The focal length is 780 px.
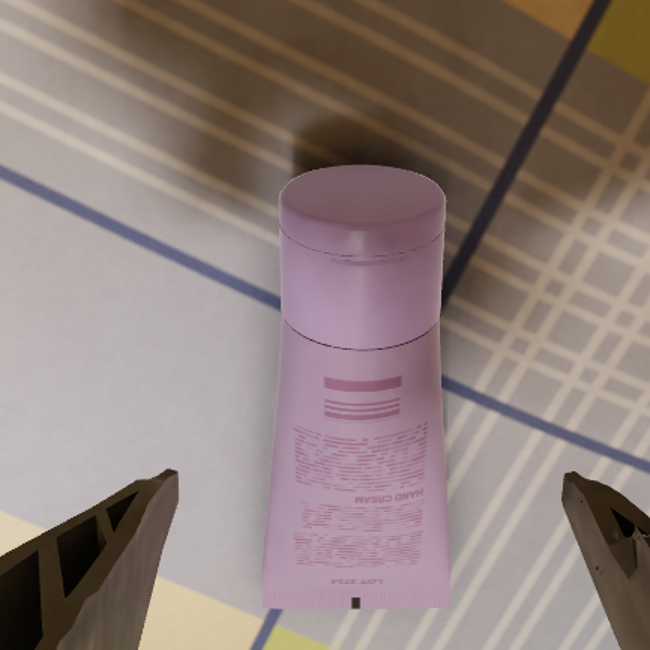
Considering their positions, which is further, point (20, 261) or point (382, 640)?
point (382, 640)

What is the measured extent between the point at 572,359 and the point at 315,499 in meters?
0.063

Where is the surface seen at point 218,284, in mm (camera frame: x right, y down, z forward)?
(-22, -9, 164)

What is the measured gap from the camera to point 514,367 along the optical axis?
0.561 ft

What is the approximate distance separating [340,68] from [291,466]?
0.080 meters

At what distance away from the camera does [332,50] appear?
146 millimetres

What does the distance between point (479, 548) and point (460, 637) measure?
0.026 m

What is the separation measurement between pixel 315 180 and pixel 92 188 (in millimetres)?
48

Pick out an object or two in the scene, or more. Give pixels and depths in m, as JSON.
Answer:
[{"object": "purple cream tube", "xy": [391, 479], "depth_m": 0.159}]

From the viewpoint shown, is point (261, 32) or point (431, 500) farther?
point (431, 500)

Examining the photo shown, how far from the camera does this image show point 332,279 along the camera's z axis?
13.0 cm

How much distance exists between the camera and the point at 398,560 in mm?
179

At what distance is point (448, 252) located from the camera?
161 mm

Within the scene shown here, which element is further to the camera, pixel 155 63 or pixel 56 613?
pixel 155 63

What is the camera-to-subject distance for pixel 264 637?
19.8 centimetres

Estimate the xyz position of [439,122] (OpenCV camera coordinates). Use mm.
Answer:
(23, -40, 151)

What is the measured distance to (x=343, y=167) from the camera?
0.483 feet

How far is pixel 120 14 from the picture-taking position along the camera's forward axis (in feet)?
0.469
